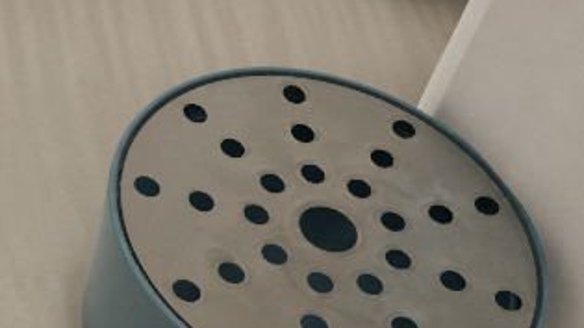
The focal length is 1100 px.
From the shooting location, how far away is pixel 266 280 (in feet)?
0.88

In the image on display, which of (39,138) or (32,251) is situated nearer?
(32,251)

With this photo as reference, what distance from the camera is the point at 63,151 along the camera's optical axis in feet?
1.14

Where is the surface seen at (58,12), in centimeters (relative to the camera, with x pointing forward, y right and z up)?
(39.6, -8.5, 5.5)

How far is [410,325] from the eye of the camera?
33.4cm

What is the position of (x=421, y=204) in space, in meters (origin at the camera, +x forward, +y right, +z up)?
(0.306, 0.036, -0.011)

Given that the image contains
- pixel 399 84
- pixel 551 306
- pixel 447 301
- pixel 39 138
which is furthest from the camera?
pixel 399 84

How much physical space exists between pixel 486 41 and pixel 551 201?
0.05 metres

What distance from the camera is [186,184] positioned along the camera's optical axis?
0.28 m

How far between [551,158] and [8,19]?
19.6 centimetres

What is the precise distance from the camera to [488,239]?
30.1cm

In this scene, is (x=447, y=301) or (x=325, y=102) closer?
(x=447, y=301)

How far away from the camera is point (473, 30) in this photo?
0.31 meters

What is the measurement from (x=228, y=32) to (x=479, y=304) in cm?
17.3

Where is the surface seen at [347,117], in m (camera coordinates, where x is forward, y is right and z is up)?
(0.322, 0.016, 0.013)

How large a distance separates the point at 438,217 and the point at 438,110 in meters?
0.03

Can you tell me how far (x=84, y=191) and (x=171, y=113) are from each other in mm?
54

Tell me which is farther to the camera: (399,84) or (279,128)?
(399,84)

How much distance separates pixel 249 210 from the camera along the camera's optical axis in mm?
348

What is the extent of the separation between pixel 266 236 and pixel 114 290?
1.63 inches

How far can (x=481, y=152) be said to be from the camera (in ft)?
1.06

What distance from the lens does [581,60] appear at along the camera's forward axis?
28.5 centimetres

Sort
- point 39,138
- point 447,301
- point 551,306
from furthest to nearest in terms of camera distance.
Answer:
point 39,138
point 551,306
point 447,301
